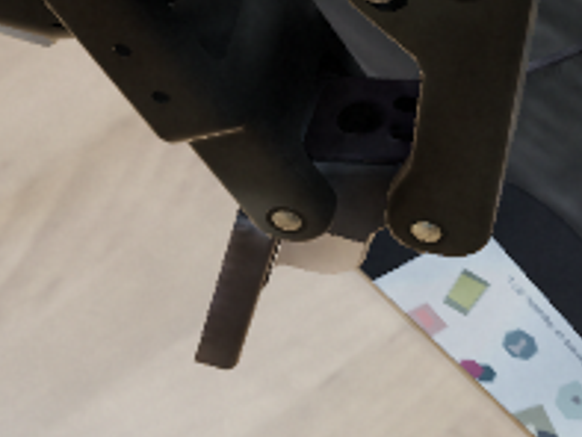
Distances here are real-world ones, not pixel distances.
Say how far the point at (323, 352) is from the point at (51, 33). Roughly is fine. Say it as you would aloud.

twenty-six centimetres

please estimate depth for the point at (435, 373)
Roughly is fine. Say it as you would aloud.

sixty centimetres

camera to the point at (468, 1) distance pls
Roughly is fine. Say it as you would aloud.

thirty-two centimetres

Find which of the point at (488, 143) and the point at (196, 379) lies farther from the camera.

the point at (196, 379)

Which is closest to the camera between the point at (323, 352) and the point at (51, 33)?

the point at (51, 33)

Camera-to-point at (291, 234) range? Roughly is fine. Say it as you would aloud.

thirty-seven centimetres

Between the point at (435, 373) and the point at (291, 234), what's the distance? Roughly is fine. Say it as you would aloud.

twenty-four centimetres

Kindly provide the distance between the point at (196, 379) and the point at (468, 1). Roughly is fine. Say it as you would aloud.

twenty-seven centimetres

